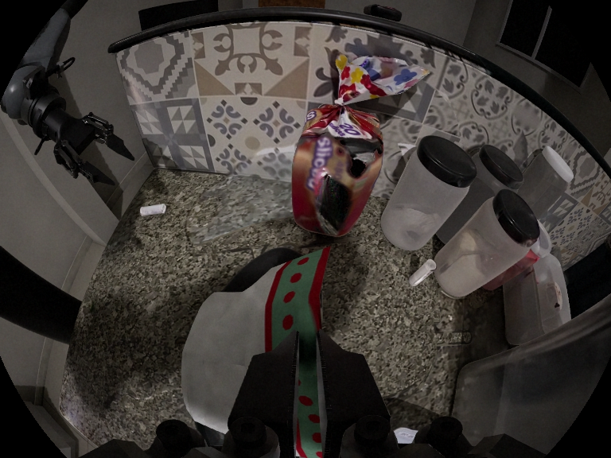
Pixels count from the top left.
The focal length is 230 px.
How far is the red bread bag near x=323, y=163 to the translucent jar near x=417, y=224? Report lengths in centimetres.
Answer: 16.5 centimeters
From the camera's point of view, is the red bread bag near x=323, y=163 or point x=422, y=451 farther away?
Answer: the red bread bag near x=323, y=163
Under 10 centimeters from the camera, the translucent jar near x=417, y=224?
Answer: no
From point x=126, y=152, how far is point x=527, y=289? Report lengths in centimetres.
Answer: 67.9 centimeters
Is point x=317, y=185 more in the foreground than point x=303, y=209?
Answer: yes
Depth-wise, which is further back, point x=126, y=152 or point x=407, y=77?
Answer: point x=126, y=152
